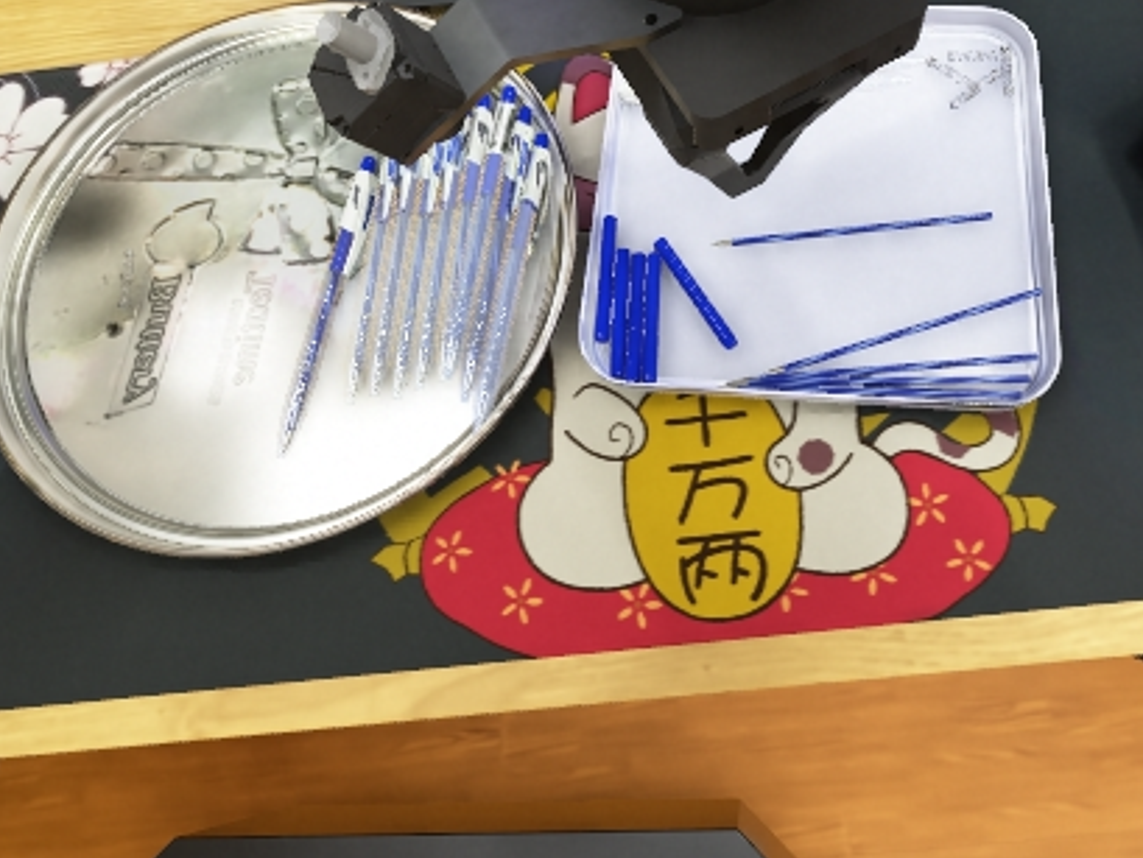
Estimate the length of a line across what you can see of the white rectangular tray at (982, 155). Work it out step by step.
True size ≈ 18.9 cm
Edge pixels: (595, 208), (1050, 208)
Size in the image = 1050 - 595 = 455 px
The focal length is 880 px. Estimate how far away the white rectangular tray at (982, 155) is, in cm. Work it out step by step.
Depth = focal length · true size / size in the image = 880 · 18.9 / 455 = 36.6 cm
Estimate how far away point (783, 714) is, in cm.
99.1
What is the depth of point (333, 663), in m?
0.321
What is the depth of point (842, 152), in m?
0.382
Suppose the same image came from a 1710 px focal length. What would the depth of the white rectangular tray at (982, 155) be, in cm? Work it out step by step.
Depth = focal length · true size / size in the image = 1710 · 18.9 / 455 = 71.0 cm
